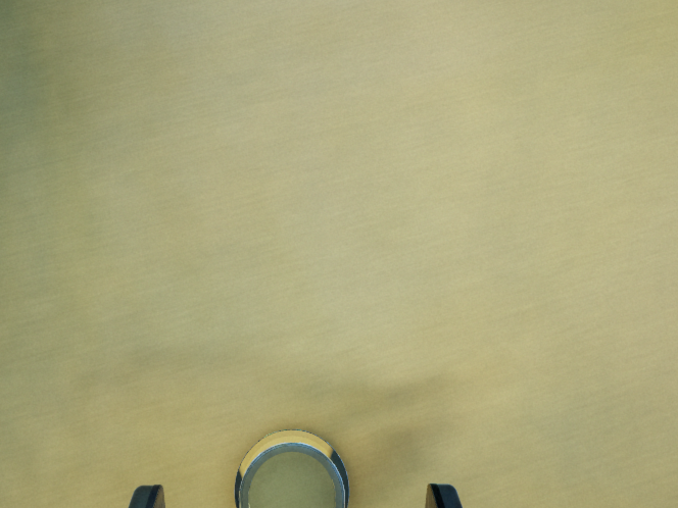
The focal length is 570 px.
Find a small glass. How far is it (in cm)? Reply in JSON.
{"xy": [281, 466], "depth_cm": 20.9}
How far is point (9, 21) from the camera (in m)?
0.32
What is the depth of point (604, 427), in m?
0.25
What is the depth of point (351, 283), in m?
0.27
